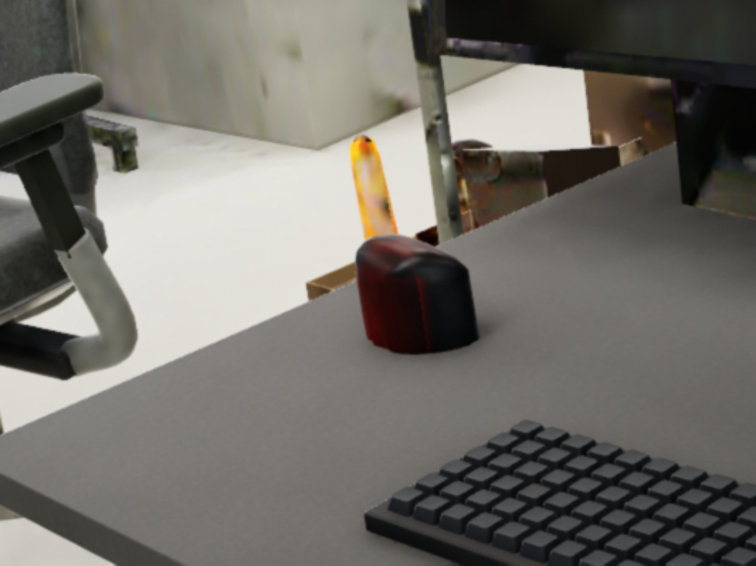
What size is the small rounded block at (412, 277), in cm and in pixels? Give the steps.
True size ≈ 7.7 cm
Edge pixels: (406, 235), (425, 354)
Apparent size = √((425 - 406)² + (354 - 235)²) = 121 px
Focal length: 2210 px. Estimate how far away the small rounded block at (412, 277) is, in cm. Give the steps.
Distance = focal length × true size / apparent size = 2210 × 7.7 / 121 = 140.6 cm
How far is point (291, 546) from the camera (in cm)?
118.6
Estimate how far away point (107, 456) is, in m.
1.33
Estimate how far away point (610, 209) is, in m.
1.60
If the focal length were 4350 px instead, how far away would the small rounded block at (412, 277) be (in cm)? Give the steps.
Distance = focal length × true size / apparent size = 4350 × 7.7 / 121 = 276.8 cm
